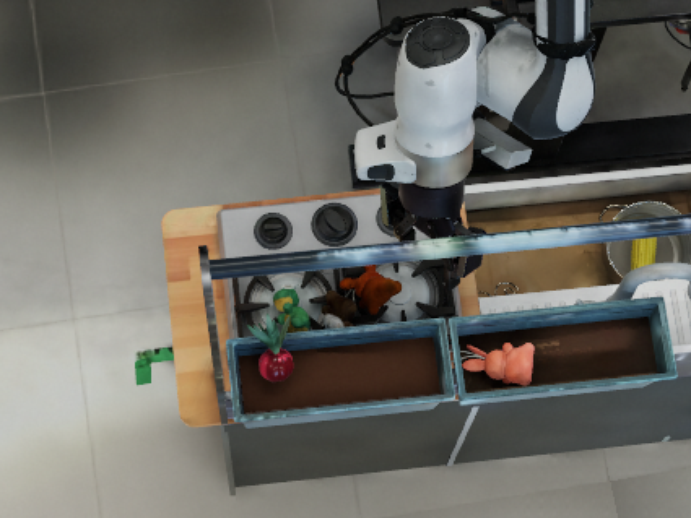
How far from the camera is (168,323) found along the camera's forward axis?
2898 millimetres

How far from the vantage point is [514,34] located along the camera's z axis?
1939mm

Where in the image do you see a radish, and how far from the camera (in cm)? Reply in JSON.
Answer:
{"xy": [275, 367], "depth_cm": 211.0}

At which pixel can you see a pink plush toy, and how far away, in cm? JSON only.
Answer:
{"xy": [516, 364], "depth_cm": 213.3}

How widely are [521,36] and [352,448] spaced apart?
847 mm

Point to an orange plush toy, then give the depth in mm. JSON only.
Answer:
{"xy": [369, 296], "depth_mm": 2248}

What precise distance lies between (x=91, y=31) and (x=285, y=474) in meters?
0.86

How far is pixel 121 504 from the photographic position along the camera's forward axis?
9.197 feet

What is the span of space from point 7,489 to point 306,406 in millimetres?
845

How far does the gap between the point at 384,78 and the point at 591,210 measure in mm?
686

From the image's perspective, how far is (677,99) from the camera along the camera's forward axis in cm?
305.2

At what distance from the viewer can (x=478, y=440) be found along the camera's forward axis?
263.5 cm

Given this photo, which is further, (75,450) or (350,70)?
(75,450)

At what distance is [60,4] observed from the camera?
3.07 metres

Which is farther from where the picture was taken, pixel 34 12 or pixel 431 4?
pixel 34 12

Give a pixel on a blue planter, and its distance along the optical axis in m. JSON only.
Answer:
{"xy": [391, 379], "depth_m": 2.151}

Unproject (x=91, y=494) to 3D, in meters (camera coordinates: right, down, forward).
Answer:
(-0.396, 0.368, 2.806)

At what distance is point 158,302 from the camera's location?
2.91 metres

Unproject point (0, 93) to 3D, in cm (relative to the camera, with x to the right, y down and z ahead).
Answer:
(-57.5, -27.7, 301.4)

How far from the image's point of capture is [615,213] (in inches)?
96.97

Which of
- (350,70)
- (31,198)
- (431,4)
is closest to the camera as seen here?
(350,70)
